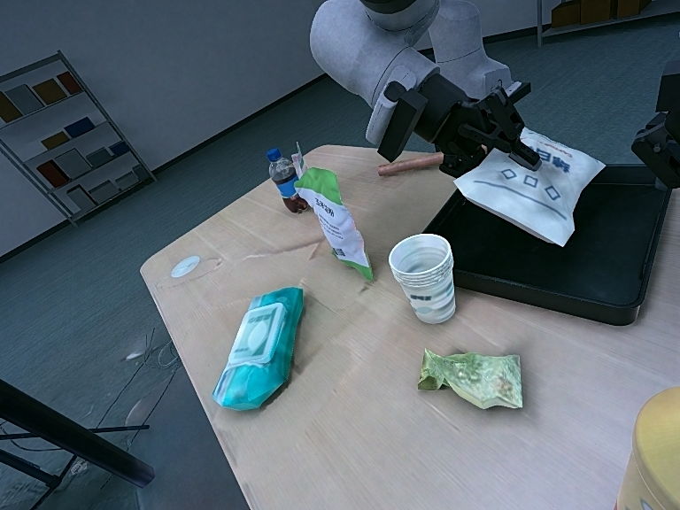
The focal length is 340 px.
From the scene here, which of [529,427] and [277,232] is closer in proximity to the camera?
[529,427]

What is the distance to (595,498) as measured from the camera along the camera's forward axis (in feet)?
0.874

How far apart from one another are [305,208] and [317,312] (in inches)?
13.94

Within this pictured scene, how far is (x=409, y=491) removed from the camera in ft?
1.031

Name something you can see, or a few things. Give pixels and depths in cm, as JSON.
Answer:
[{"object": "crumpled green bag", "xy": [490, 379], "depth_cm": 32.5}, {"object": "white bag", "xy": [528, 205], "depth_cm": 39.0}, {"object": "brown wooden rolling pin", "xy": [438, 158], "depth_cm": 75.3}, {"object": "teal wet wipes pack", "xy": [261, 367], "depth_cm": 43.8}]

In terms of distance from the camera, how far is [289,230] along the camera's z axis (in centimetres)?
78.7

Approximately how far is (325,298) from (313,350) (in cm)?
9.9

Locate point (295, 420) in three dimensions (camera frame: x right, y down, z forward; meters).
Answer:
(-0.054, 0.199, 0.412)

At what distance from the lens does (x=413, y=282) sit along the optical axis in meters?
0.392

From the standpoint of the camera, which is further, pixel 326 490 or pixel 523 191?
pixel 523 191

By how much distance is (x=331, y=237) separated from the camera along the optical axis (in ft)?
1.825

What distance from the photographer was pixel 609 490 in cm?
26.7

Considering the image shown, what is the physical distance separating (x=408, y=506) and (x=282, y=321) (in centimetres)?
26.7

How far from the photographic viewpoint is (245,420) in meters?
0.438

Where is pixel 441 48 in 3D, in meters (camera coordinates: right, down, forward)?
(0.237, -0.483, 0.800)

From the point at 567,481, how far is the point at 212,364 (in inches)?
18.39

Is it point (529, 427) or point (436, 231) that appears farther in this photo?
point (436, 231)

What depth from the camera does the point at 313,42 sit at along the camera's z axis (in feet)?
1.509
